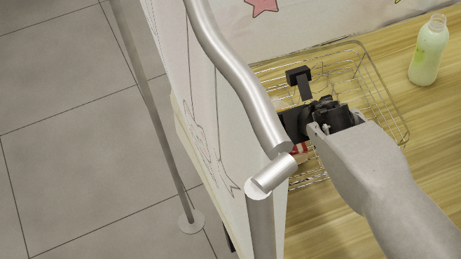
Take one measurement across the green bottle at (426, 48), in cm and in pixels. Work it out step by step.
True size ~ 6.5 cm
Edges: (416, 45), (443, 53)
Size in pixels = sqrt((443 - 416)**2 + (53 - 45)**2) = 28 px
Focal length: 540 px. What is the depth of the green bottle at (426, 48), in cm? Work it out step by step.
Depth = focal length * true size / size in pixels = 540 * 6.5 / 28 = 125.4 cm
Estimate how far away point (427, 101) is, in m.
1.328
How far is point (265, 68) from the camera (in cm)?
140.8
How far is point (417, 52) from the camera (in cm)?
128.0
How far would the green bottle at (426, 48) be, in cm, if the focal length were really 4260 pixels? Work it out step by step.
Depth = focal length * true size / size in pixels = 4260 * 6.5 / 28 = 988.9 cm
